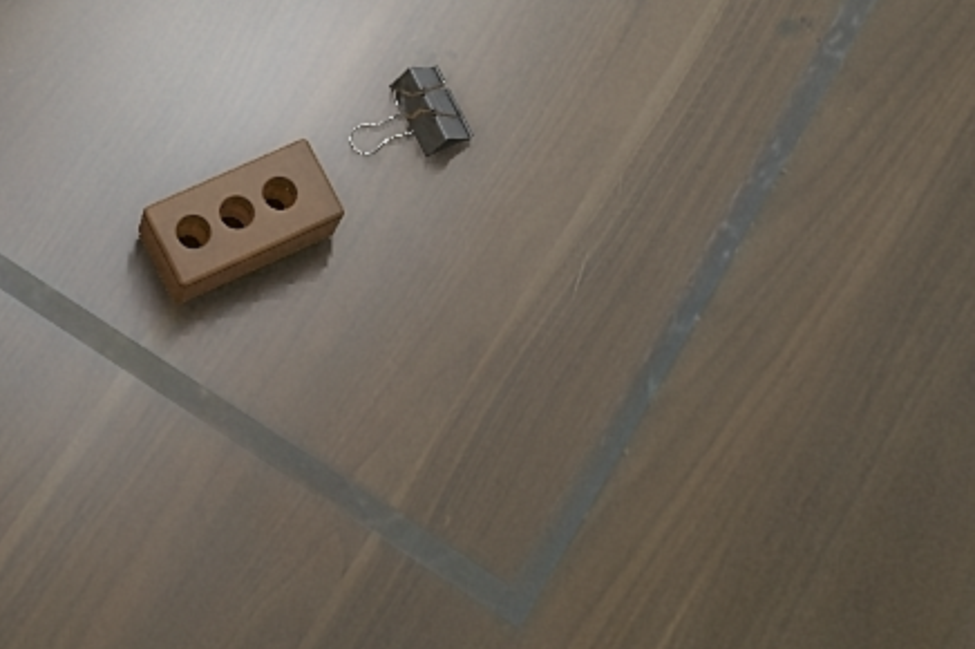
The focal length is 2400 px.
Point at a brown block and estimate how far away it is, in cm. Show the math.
Location: (242, 249)
Edge pixels: (152, 260), (328, 180)
Size in the image = √((328 - 152)² + (260 - 180)²) = 193 px
True size ≈ 11.5 cm
Distance = focal length · true size / size in the image = 2400 · 11.5 / 193 = 143.0 cm
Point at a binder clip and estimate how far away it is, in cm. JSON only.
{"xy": [421, 99], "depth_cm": 146.7}
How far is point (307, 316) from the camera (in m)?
1.435
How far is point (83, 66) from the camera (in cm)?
147.1
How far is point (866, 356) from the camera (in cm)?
147.3
